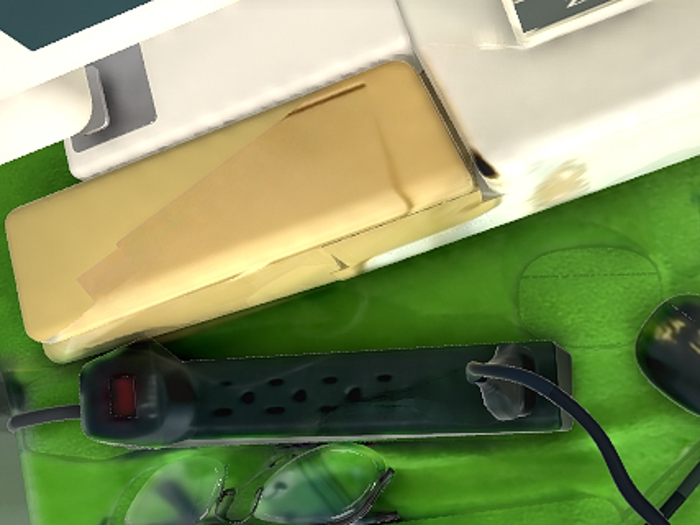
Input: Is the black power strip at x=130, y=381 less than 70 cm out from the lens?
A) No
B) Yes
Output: B)
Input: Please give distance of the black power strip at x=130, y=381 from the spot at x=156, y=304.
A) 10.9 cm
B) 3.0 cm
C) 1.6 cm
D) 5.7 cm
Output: D)
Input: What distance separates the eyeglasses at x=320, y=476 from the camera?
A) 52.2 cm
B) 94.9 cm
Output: A)
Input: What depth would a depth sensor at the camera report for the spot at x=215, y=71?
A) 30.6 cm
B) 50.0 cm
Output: B)
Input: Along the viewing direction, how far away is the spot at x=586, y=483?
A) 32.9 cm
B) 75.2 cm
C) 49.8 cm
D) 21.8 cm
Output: C)
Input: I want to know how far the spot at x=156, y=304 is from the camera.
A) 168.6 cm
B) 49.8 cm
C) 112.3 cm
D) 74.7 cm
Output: B)
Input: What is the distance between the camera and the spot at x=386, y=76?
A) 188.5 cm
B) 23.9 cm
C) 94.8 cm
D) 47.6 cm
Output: D)
